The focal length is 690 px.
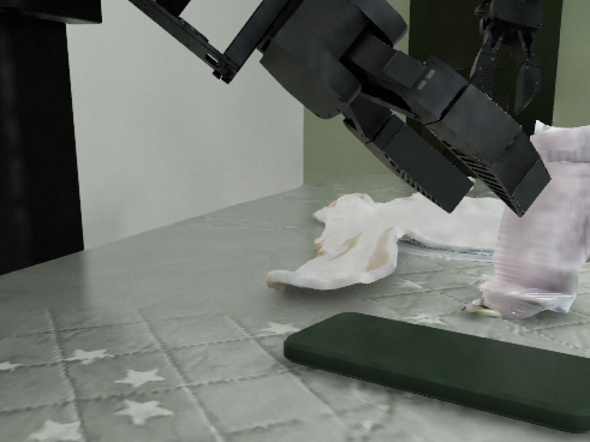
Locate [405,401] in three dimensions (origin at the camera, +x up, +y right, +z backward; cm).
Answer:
(-8.1, 5.0, -30.1)

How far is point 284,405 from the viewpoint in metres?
0.299

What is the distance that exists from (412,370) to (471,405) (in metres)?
0.031

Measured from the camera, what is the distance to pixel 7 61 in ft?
3.354

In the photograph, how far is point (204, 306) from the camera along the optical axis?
0.450 m

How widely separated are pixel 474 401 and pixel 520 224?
0.599ft

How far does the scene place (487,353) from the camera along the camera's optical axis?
327mm

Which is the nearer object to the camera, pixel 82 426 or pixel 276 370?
pixel 82 426

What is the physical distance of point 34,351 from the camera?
1.218ft

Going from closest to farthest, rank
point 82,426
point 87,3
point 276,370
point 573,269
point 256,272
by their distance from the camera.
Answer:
point 82,426
point 276,370
point 573,269
point 256,272
point 87,3

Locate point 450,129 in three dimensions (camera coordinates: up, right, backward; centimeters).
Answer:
(4.5, 7.7, -34.2)

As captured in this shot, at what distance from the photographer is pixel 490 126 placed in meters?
0.342

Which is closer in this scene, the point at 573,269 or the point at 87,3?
the point at 573,269

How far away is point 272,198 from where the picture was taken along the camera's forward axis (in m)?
0.967

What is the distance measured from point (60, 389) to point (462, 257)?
0.375m

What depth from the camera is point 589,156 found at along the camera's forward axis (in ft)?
1.412

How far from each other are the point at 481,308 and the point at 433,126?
13.7cm
